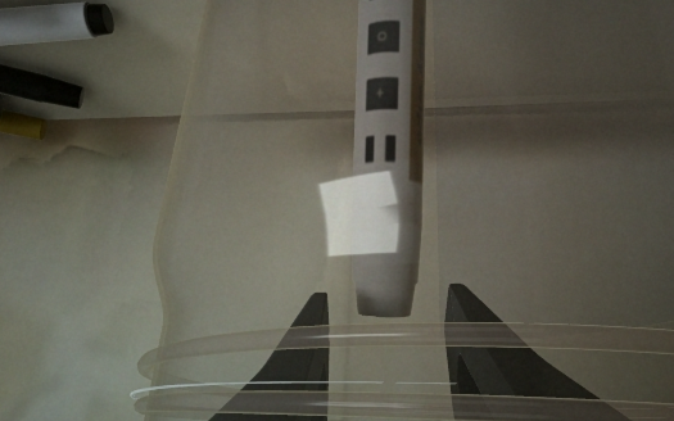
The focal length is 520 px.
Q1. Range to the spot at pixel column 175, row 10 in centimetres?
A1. 23.3

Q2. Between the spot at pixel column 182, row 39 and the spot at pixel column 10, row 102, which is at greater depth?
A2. spot at pixel column 10, row 102

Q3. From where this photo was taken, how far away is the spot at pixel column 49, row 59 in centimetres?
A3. 27.1

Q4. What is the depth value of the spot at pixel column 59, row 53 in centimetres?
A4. 26.6

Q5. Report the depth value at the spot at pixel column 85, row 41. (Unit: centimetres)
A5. 25.6

